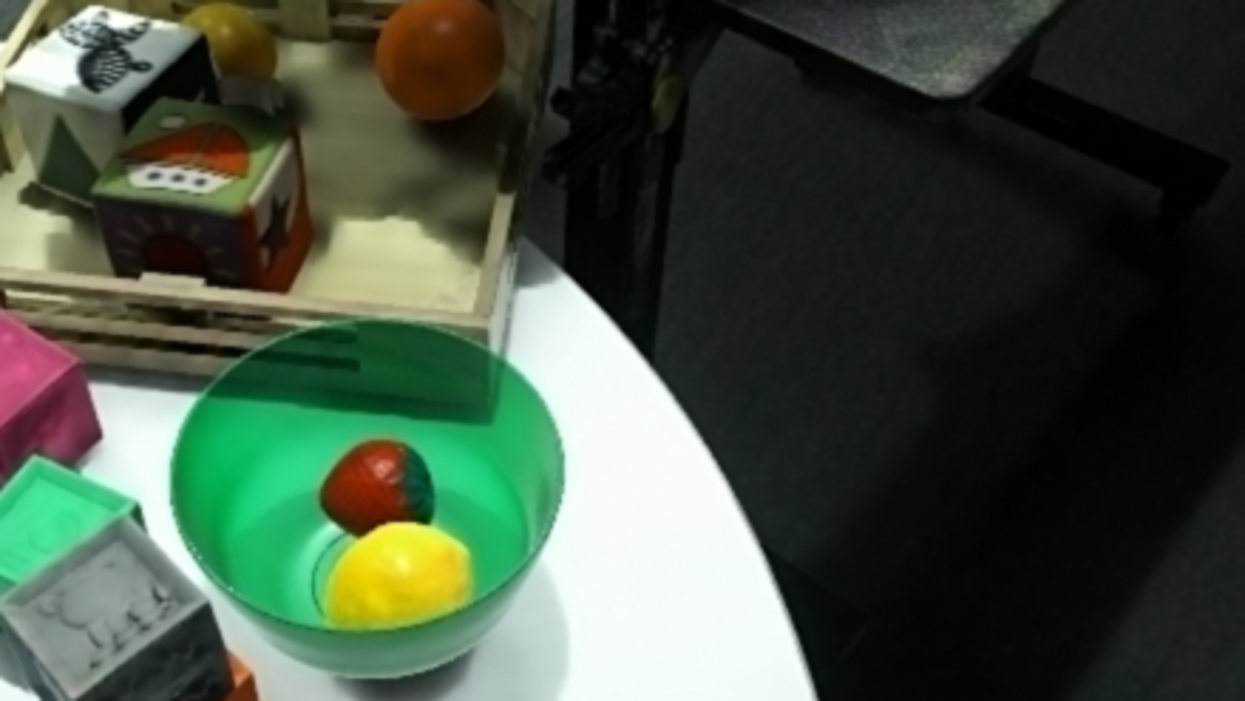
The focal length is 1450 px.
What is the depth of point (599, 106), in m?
0.839
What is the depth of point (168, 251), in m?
0.694
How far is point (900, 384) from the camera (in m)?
1.644
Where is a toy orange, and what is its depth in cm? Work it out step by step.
Pixel: (443, 61)
Edges: (377, 55), (504, 55)
Span in pixels = 504 − 377 = 127 px
True span ≈ 7.0 cm
Distance = focal length × true span ÷ span in pixels = 1450 × 7.0 ÷ 127 = 79.9 cm
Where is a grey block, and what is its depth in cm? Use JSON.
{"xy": [126, 682], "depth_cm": 47.9}
